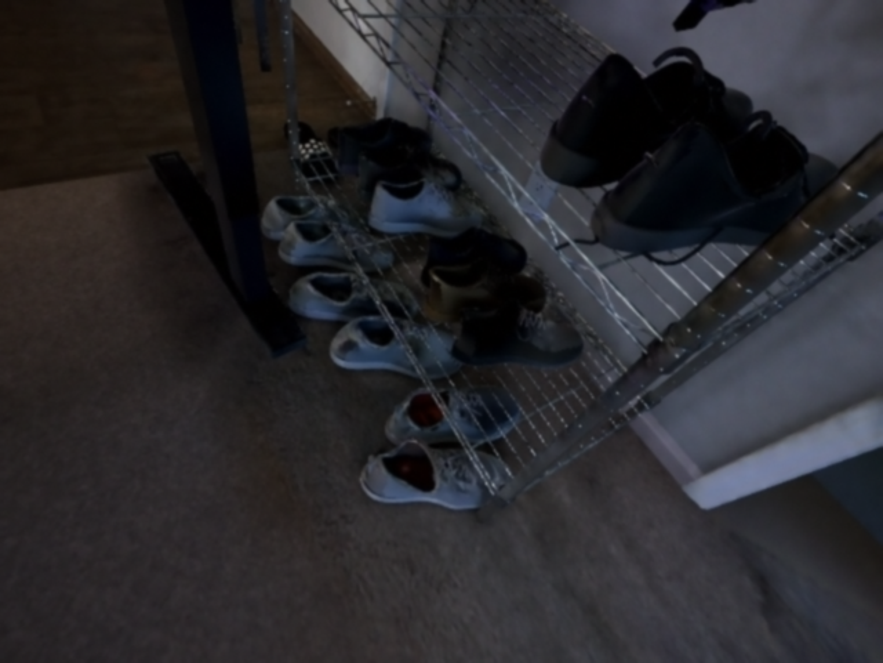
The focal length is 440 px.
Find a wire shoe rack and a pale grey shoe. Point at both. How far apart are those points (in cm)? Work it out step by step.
Wire shoe rack: pixel (860, 181), depth ≈ 22.3 cm
Pale grey shoe: pixel (414, 200), depth ≈ 93.2 cm
Gap across the image ≈ 33.6 cm
Depth gap = 93.2 - 22.3 = 70.9 cm
Distance = sqrt(gap across the image^2 + depth gap^2) = sqrt(33.6^2 + 70.9^2) = 78.5 cm
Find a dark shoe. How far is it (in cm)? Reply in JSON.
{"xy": [493, 326], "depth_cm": 82.8}
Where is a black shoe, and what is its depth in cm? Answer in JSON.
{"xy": [705, 176], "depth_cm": 34.3}
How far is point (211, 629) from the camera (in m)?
0.636
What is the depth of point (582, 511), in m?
0.856
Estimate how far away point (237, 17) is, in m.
0.787
